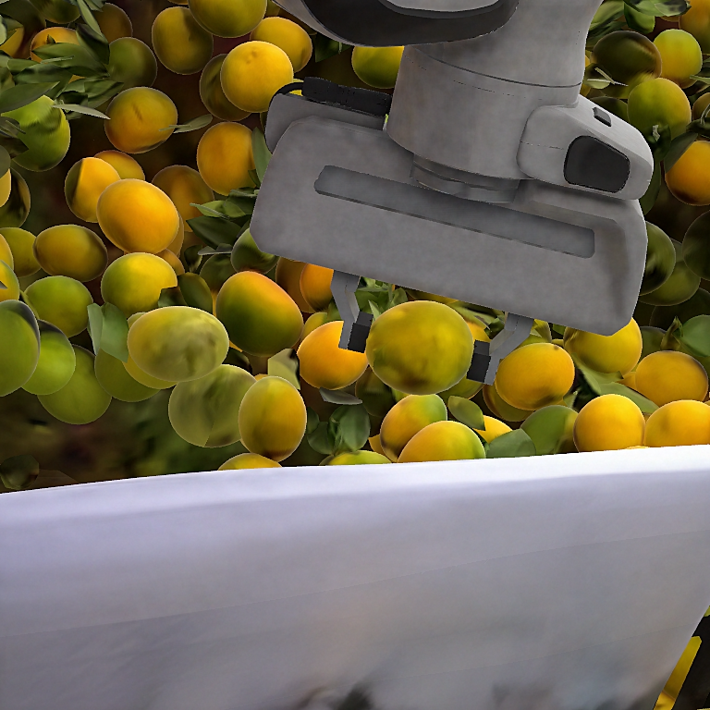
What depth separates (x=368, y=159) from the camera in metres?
0.645

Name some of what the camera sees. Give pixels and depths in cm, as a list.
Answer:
- orange [419, 335]: 67.6 cm

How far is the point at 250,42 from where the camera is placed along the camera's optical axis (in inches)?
41.37

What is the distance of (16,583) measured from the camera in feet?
1.381

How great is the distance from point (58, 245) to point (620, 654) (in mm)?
593

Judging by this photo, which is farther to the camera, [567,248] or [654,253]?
[654,253]

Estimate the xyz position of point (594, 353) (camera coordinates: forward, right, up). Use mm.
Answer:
(962, 176, 1)

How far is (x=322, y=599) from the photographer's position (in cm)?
48.7

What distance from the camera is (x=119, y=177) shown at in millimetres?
1089

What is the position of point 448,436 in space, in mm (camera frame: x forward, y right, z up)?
(829, 60, -52)

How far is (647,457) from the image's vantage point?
0.569 m

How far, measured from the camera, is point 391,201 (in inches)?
25.79

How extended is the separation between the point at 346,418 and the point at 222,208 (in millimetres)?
237

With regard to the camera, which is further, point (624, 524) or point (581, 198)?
point (581, 198)

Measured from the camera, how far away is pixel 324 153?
0.646m

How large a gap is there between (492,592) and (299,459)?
19.61 inches

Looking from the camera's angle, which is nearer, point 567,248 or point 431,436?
point 567,248

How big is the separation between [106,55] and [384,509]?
72.8cm
